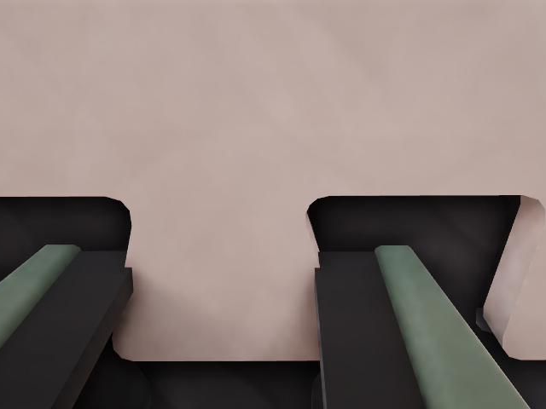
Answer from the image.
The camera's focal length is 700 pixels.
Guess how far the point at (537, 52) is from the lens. 7.2 centimetres
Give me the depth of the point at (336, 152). 7.6 centimetres
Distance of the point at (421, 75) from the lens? 7.3 centimetres
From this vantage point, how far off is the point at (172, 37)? 7.3 centimetres
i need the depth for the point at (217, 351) 8.3 centimetres
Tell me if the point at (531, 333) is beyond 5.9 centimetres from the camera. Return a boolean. true
